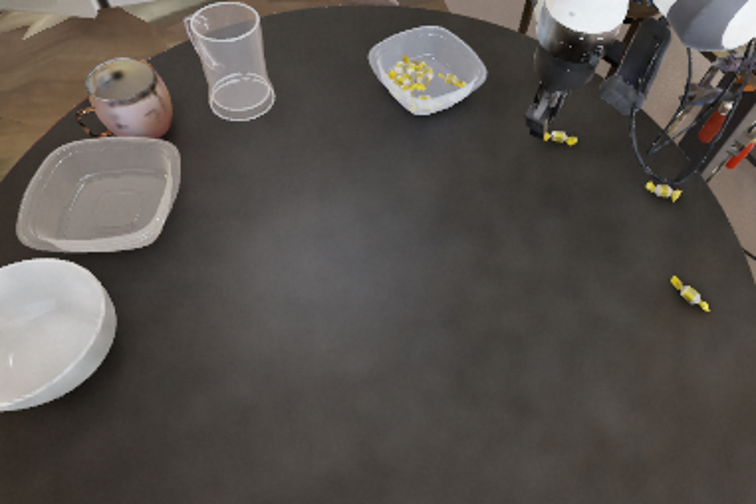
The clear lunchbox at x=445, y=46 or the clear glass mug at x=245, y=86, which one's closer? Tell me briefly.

Looks like the clear glass mug.

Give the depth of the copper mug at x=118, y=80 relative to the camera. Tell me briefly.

Close to 77.3 centimeters.

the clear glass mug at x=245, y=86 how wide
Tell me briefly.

roughly 8.6 centimeters

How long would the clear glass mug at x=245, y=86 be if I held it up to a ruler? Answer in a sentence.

It measures roughly 17.5 centimeters.

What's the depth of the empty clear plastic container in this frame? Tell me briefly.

Approximately 72.3 centimeters.

